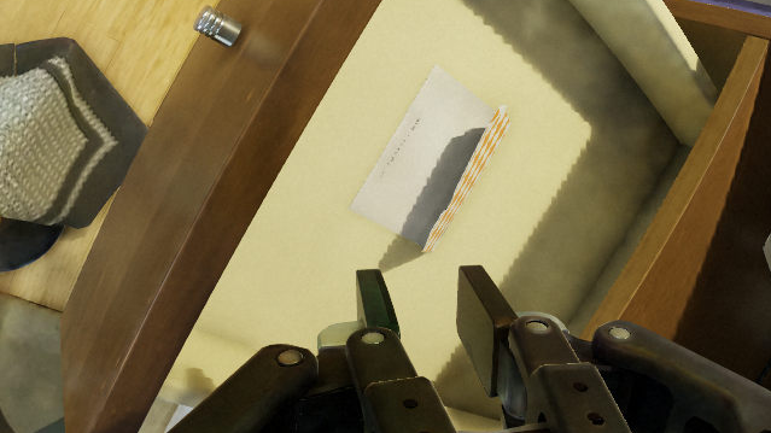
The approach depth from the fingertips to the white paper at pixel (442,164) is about 7.0 inches.
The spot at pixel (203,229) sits 2.8 inches from the gripper's fingertips.
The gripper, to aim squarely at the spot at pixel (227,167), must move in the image up.
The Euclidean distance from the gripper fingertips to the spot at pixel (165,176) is 4.5 inches.
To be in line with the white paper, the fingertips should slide 1.7 inches right.
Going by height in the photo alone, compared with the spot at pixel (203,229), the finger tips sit lower.
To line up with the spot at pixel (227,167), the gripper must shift left.
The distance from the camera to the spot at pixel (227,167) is 7.0 inches.
